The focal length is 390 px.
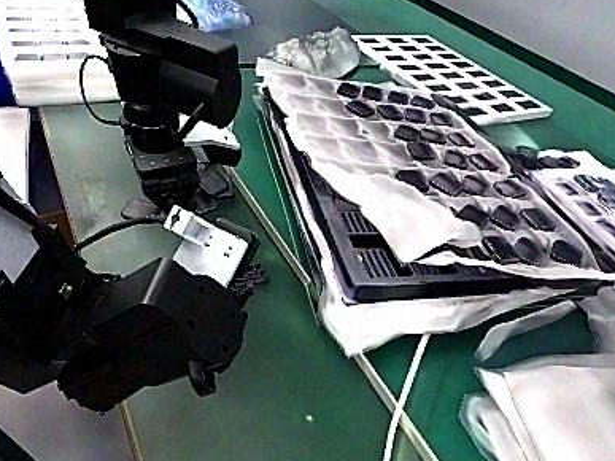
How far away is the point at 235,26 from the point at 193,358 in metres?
1.101

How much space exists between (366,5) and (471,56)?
1.547ft

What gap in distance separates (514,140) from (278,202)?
0.615 m

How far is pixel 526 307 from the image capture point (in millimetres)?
523

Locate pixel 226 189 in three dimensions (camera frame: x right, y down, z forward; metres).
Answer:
(-0.117, -0.048, 0.581)

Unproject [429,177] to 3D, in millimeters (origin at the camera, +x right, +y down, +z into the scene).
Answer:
(183, -68, 611)

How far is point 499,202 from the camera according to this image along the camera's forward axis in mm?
595

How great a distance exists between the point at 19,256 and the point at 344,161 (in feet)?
1.464

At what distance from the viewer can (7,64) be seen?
2.123 feet

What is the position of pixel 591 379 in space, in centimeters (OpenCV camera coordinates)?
(29.7, 16.0, 39.3)

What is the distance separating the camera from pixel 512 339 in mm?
476

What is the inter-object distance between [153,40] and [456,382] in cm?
44.8

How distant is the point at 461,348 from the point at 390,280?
5.36 inches

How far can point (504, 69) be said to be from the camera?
4.317 ft

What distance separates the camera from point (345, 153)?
0.605 meters

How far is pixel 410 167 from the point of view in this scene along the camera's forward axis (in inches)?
24.25

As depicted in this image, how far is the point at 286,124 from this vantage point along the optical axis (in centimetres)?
62.4

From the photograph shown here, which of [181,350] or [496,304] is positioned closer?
[181,350]

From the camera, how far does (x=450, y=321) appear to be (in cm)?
43.5
